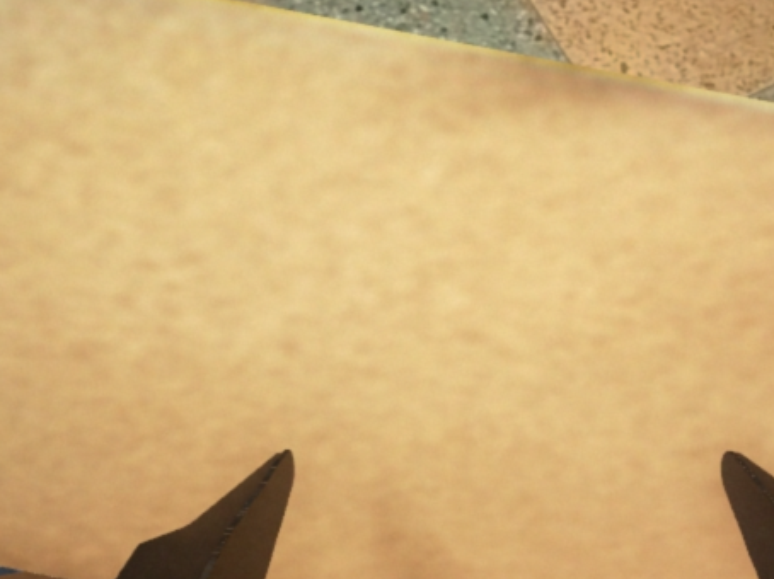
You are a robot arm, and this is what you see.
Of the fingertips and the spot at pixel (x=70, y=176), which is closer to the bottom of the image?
the fingertips
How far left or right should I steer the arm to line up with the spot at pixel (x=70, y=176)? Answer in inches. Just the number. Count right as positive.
-3.8
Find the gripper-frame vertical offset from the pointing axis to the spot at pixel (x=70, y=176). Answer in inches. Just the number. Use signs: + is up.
1.9
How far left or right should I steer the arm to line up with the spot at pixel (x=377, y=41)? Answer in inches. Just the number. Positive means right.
-1.0
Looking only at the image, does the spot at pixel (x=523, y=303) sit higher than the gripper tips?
yes
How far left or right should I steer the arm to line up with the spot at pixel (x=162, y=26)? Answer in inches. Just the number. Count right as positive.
-2.8
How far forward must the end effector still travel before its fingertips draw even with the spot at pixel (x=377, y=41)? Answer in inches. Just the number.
1.2
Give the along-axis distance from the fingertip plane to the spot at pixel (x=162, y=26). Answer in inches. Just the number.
1.3
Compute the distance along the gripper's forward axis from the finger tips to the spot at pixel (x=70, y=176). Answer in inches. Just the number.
1.3
